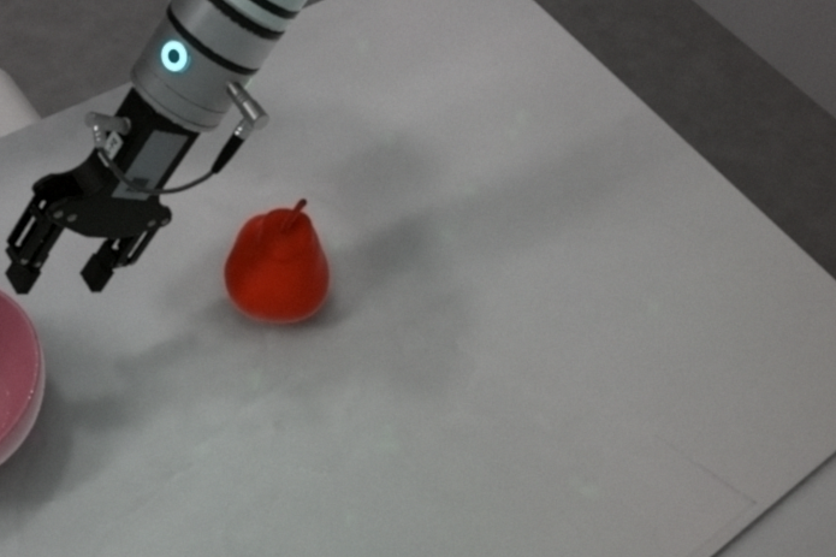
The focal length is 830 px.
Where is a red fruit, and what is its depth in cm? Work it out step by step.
Location: (273, 290)
Edges: (255, 215), (293, 321)
Size in the image = sqrt((293 - 255)^2 + (321 - 215)^2) = 113 px
Real size ≈ 8.3 cm
Distance from the camera = focal length * real size / size in the image = 830 * 8.3 / 113 = 61.0 cm
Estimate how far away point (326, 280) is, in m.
0.627
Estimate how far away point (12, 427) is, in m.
0.515
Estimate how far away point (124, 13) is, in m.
1.840
